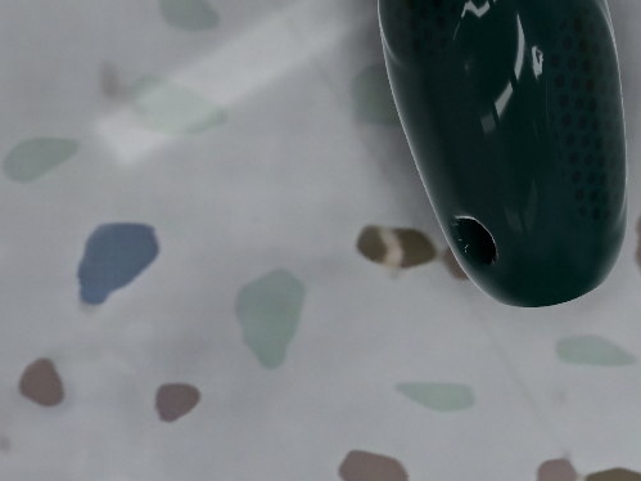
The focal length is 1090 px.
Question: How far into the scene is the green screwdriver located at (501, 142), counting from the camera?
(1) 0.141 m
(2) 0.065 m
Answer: (1)

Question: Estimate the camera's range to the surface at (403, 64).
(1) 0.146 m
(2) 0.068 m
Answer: (1)

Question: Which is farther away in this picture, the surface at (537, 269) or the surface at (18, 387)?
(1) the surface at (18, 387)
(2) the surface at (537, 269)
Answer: (1)

